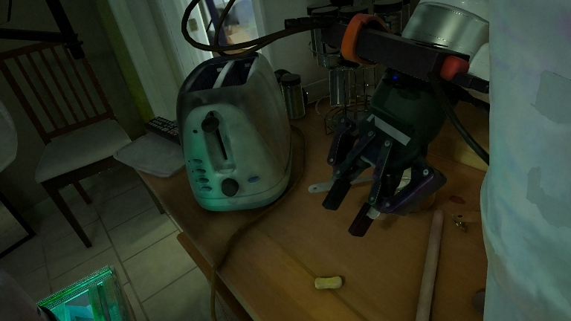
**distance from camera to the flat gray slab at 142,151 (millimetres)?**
731

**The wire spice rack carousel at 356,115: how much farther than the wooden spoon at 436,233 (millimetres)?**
239

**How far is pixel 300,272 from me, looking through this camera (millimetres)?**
418

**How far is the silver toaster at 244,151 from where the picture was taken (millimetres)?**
469

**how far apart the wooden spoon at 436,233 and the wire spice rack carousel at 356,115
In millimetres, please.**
301

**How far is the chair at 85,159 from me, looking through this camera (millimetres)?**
1677

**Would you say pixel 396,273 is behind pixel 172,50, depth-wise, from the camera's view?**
No

